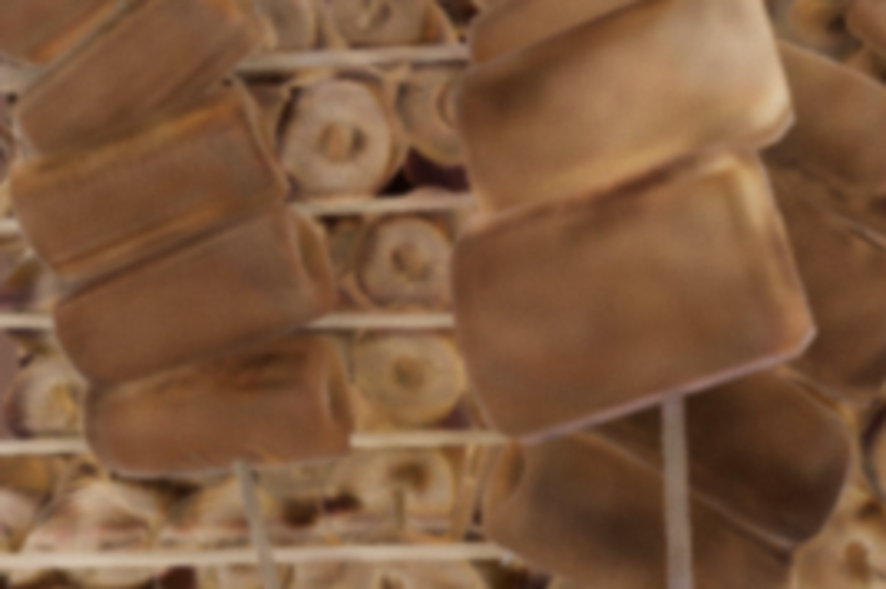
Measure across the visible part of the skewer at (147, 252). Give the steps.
Actual size ≈ 3.9 cm
Endpoints: (60, 277), (293, 211)
Apparent size = √((293 − 60)² + (277 − 211)²) = 242 px
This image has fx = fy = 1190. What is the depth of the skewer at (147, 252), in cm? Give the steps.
Depth = focal length × actual size ÷ apparent size = 1190 × 3.9 ÷ 242 = 19.2 cm
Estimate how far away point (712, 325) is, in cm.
12.4
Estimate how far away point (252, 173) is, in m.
0.178
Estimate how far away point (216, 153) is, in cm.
17.5
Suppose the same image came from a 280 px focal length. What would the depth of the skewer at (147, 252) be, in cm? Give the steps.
Depth = focal length × actual size ÷ apparent size = 280 × 3.9 ÷ 242 = 4.5 cm
